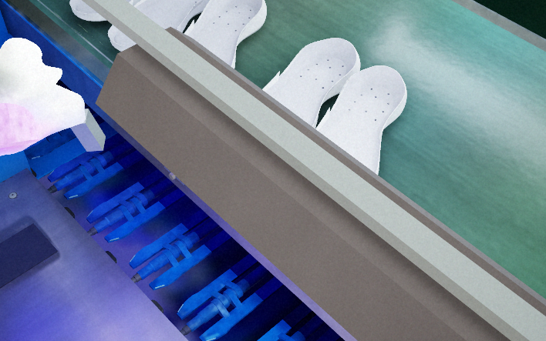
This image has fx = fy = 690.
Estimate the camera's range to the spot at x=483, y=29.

42.1 inches

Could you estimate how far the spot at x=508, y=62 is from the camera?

40.0 inches

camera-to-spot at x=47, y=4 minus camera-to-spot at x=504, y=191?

9.5 inches

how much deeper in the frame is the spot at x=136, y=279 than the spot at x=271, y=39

8.2 inches

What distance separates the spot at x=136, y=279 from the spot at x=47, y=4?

19.6 inches

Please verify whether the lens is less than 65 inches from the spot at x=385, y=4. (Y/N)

Y

